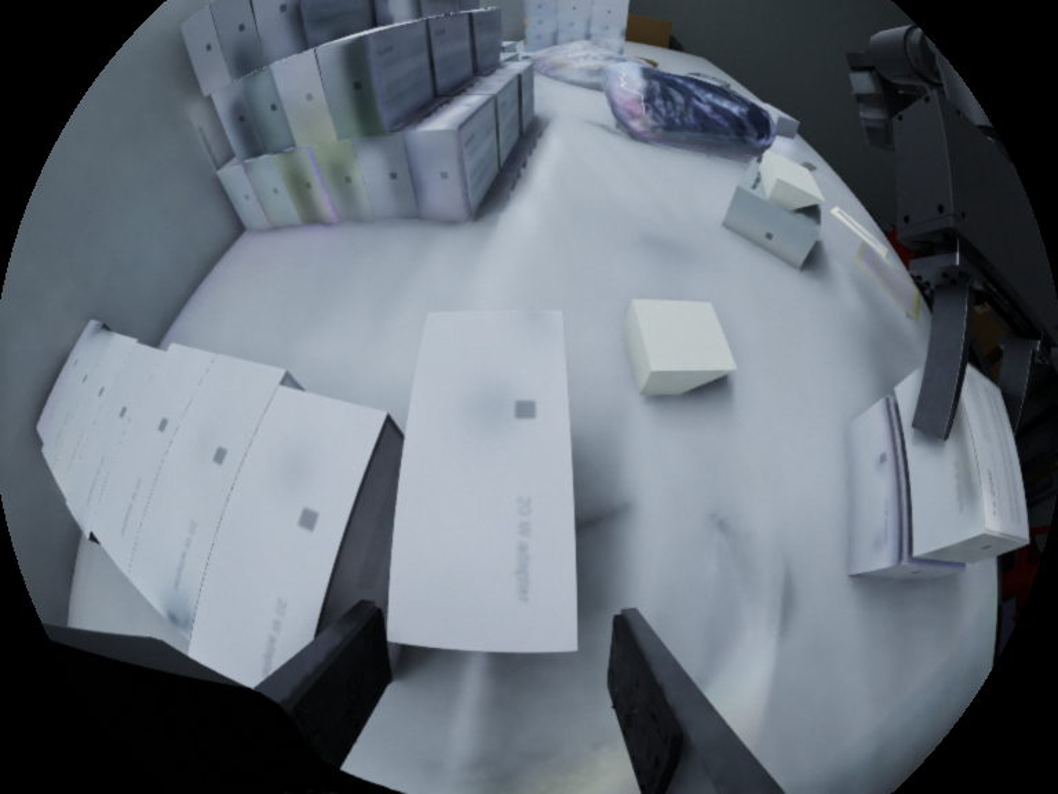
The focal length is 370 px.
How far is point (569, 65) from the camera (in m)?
0.505
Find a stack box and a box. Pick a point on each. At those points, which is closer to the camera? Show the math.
Stack box: pixel (434, 163), depth ≈ 22.6 cm
Box: pixel (504, 503), depth ≈ 8.6 cm
Depths: 8.6 < 22.6
Closer to the camera: box
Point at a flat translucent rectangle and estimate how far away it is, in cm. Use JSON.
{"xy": [882, 266], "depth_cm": 28.1}
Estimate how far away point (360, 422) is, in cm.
9.6
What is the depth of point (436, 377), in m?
0.104
